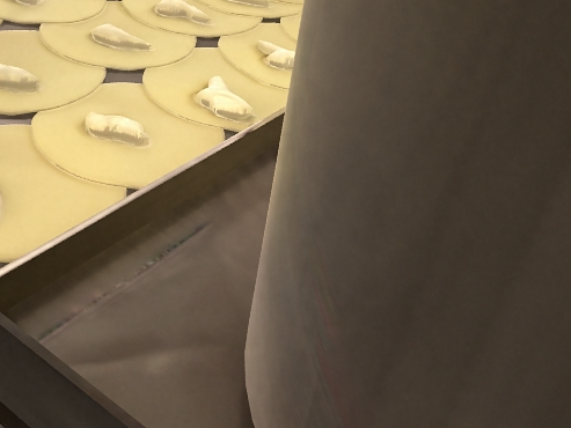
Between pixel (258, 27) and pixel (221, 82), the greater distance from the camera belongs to pixel (258, 27).
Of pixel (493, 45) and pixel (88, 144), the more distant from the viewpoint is pixel (88, 144).
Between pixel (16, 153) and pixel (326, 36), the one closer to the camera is pixel (326, 36).
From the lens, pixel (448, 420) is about thirteen centimetres away.
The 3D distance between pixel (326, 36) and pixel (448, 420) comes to seven centimetres.
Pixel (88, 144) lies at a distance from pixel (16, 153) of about three centimetres.
